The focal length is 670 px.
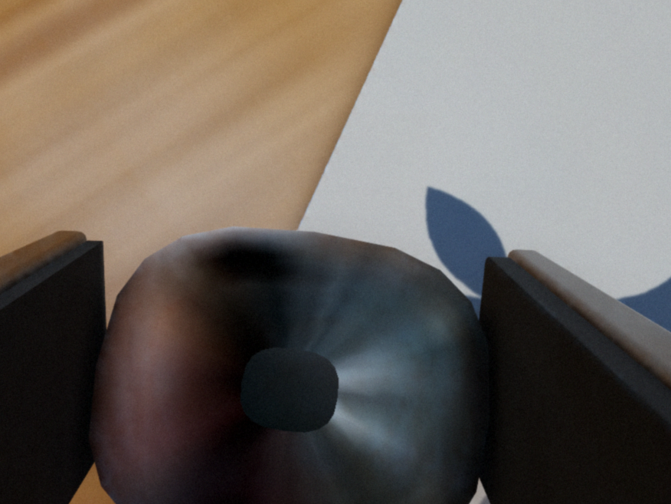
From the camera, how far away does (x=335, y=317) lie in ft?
0.257

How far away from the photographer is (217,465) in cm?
7.4

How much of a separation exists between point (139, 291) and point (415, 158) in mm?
95

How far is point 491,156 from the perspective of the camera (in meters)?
0.162

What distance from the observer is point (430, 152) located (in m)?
0.162

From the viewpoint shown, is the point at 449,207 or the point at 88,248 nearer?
the point at 88,248

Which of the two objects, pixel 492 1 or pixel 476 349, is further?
pixel 492 1

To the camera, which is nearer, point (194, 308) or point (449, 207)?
point (194, 308)

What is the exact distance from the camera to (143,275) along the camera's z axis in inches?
3.24

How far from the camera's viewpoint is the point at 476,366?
8.1cm

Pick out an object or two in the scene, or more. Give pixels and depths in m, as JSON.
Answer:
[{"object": "glossy black container", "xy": [318, 372], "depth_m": 0.076}]

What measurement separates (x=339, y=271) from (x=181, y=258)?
2.0 cm

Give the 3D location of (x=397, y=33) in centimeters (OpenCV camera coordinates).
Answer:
(1.5, -5.5, 16.9)

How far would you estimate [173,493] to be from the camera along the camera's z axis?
0.074 meters

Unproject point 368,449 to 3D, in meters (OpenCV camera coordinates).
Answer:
(0.004, 0.022, 0.075)

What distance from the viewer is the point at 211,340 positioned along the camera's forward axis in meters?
0.077

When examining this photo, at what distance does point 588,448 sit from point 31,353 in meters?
0.052

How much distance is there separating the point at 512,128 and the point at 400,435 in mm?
108
